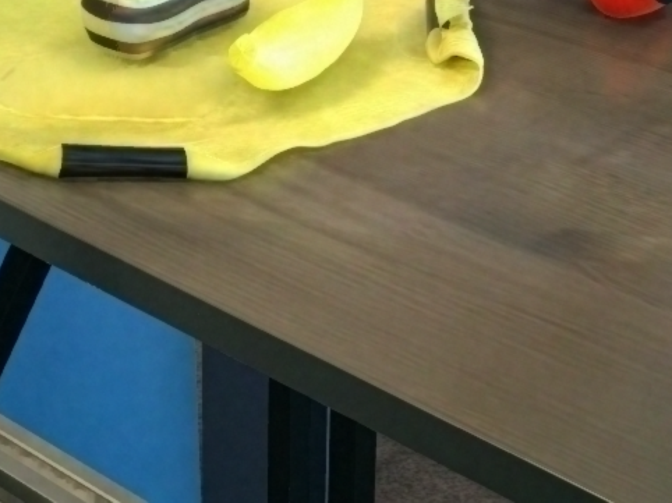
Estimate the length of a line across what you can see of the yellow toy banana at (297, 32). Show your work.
True size ≈ 3.1 cm
Edge pixels: (283, 10), (321, 71)
Size in pixels = √((321 − 283)² + (71 − 10)²) = 72 px
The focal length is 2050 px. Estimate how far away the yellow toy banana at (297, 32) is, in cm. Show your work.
Depth = focal length × true size ÷ size in pixels = 2050 × 3.1 ÷ 72 = 88.3 cm
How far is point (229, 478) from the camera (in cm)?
184.4
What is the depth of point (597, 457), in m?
0.635
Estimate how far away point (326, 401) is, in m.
0.689
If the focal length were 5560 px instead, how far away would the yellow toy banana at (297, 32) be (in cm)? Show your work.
Depth = focal length × true size ÷ size in pixels = 5560 × 3.1 ÷ 72 = 239.4 cm
